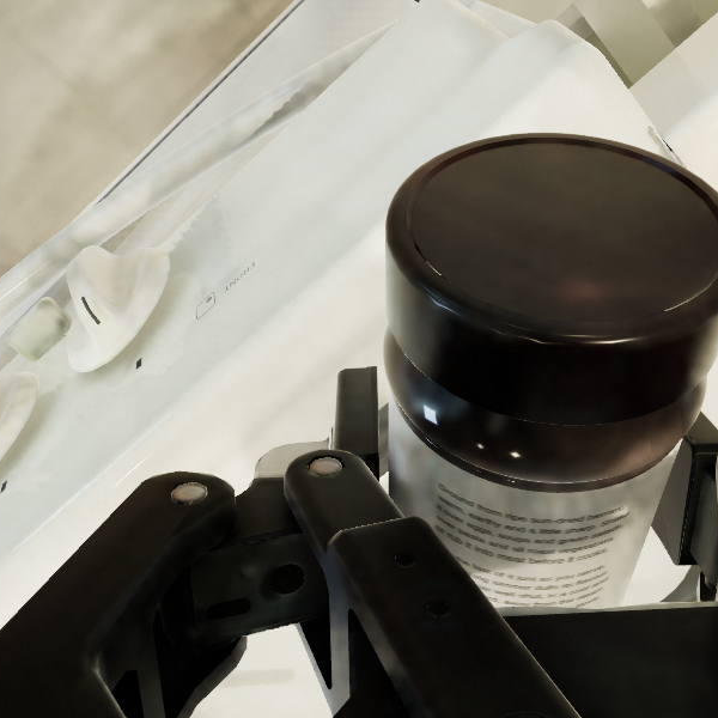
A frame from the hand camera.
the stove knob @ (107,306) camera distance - 0.306 meters
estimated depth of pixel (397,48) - 0.317 meters
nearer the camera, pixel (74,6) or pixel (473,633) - pixel (473,633)
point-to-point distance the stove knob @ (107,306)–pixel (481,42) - 0.156 meters
